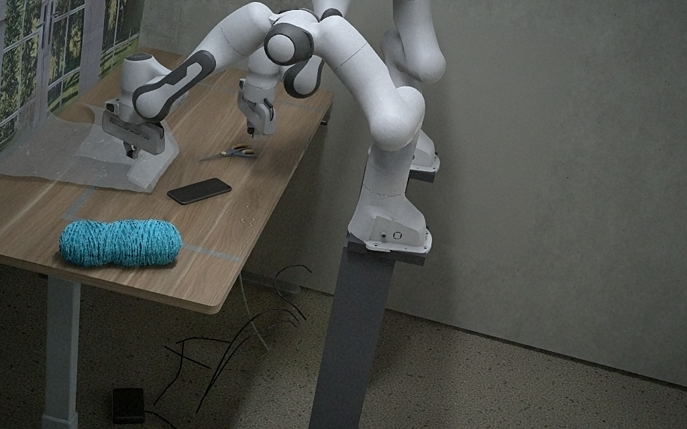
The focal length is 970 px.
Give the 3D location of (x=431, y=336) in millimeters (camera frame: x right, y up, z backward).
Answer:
(337, -468, -3732)

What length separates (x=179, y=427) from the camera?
10.049ft

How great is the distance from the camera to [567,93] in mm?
3256

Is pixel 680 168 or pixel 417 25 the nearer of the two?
pixel 417 25

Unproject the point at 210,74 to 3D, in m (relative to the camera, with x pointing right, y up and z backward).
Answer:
(-0.330, 0.349, -2.407)

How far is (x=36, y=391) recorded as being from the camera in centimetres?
309.9

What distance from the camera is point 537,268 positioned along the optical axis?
3.578 meters

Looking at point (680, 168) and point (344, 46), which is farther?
point (680, 168)

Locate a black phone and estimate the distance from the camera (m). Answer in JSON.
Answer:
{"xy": [199, 194], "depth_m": 2.610}

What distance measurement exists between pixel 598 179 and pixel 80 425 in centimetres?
190.2

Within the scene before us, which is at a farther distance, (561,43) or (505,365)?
(505,365)

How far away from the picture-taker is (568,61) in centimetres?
320.6

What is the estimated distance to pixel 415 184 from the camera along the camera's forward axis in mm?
3536

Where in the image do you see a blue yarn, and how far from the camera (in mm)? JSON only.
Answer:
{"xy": [116, 242], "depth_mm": 2216}

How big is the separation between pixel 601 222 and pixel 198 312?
1.504 m

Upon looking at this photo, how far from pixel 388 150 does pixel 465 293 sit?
58.30 inches

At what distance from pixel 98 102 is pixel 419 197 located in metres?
1.203

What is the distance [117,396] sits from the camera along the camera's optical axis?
3.096 metres

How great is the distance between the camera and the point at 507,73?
3.271 metres
